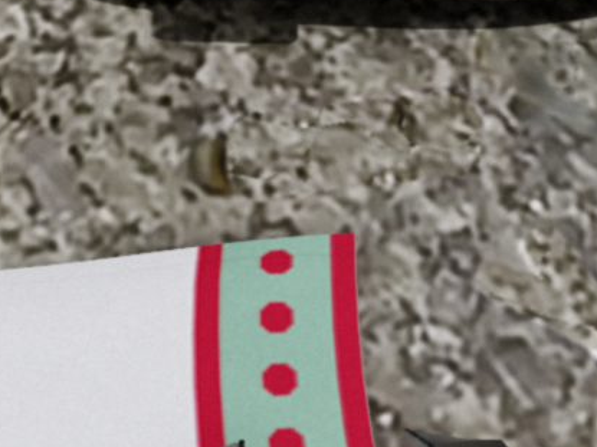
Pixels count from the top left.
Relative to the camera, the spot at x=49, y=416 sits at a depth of twenty-five centimetres.
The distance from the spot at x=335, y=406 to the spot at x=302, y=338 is two centimetres.
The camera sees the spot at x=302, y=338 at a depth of twenty-seven centimetres.
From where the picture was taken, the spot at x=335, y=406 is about twenty-six centimetres away.
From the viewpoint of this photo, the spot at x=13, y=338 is twenty-six centimetres away.
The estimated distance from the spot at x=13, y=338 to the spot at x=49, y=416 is two centimetres.
